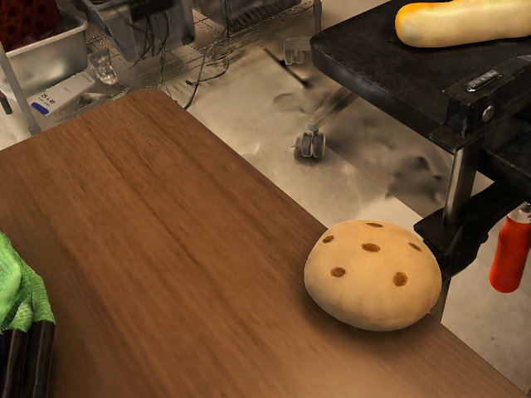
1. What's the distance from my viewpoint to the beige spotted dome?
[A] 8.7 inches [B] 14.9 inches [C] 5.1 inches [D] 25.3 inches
[A]
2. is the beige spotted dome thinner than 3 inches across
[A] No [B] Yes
[B]
